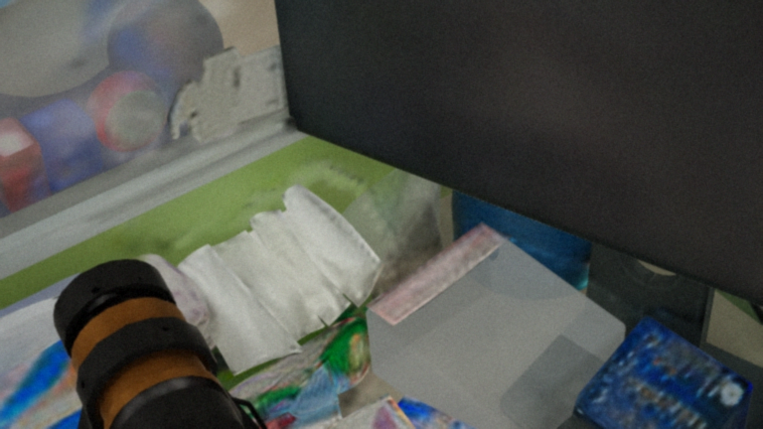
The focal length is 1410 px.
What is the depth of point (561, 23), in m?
0.870
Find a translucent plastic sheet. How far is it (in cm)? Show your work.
Position in the image: (496, 352)
Opposite edges: (406, 276), (574, 407)
Apparent size = √((574 − 406)² + (407 − 276)²) = 213 px
True size ≈ 15.9 cm
Depth = focal length × true size ÷ apparent size = 1410 × 15.9 ÷ 213 = 105.3 cm
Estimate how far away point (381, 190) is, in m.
1.151
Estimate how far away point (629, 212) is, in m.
0.939
